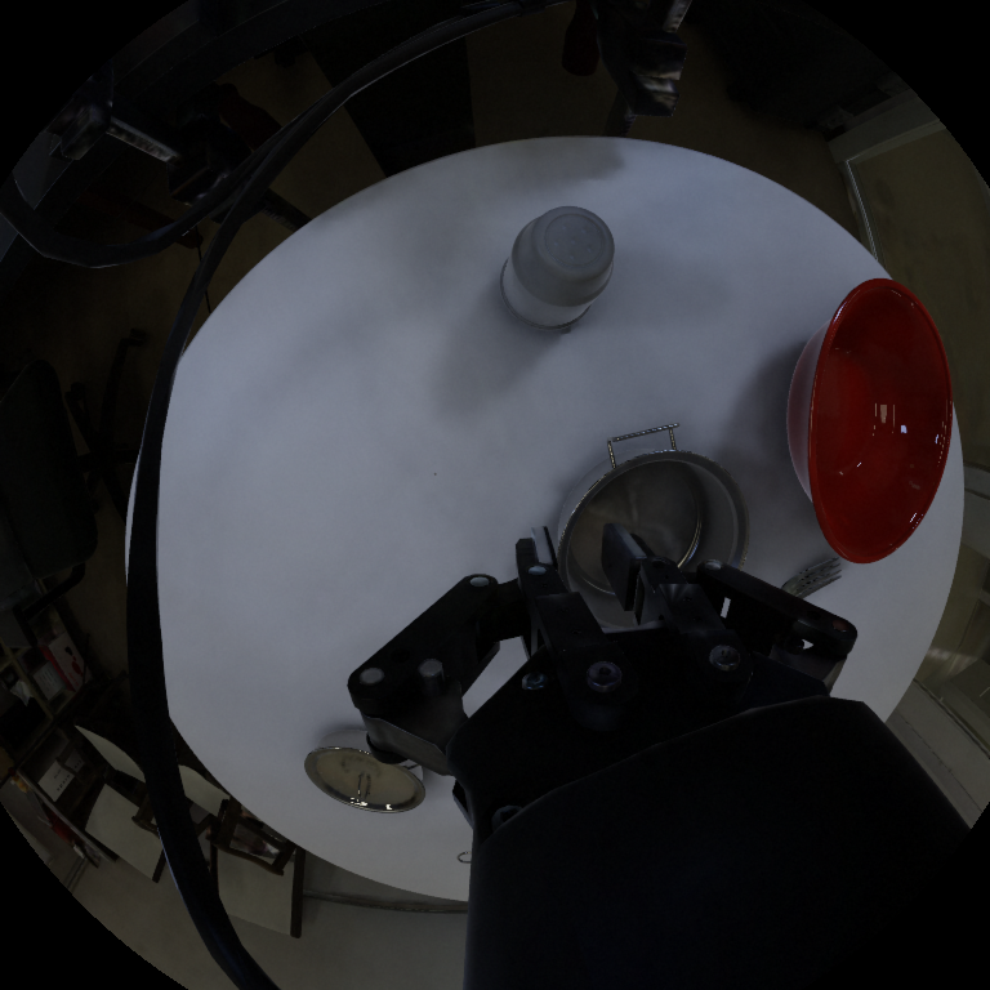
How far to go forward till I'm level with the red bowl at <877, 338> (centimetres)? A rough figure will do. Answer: 3 centimetres.
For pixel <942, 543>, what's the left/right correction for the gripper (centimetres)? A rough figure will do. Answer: Right 44 centimetres.
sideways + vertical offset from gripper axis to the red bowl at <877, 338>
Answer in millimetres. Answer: Right 209 millimetres / up 119 millimetres.
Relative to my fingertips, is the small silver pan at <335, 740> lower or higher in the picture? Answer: Lower.
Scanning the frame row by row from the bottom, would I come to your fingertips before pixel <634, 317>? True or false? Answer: True.
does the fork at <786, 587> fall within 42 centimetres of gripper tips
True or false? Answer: True.
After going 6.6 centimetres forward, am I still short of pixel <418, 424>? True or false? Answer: False.
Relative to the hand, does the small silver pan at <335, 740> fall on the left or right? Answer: Left.
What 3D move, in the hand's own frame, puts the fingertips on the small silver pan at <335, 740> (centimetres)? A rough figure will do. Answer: Left 15 centimetres / down 18 centimetres / forward 2 centimetres.
